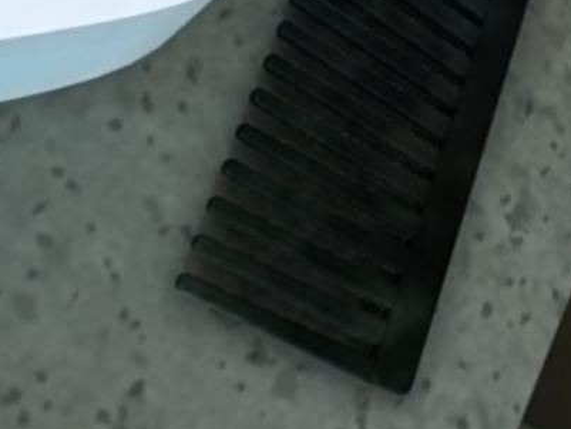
how far apart pixel (355,16) and the black comb seen at (500,37) Answer: Around 4.1 cm, point to point.
Between pixel (207,53) and pixel (106,243), what's the distance? Answer: About 4.7 cm apart.
depth of the black comb seen at (500,37) Answer: 23.0 cm, roughly.
Please report the distance between the lens and pixel (439,200). Answer: Approximately 21.3 cm.
How far does the camera sit from pixel (547,345)? Answer: 23.0 cm or so.
So how far away from us is pixel (214,243) in this picture? Answer: Its depth is about 18.4 cm.
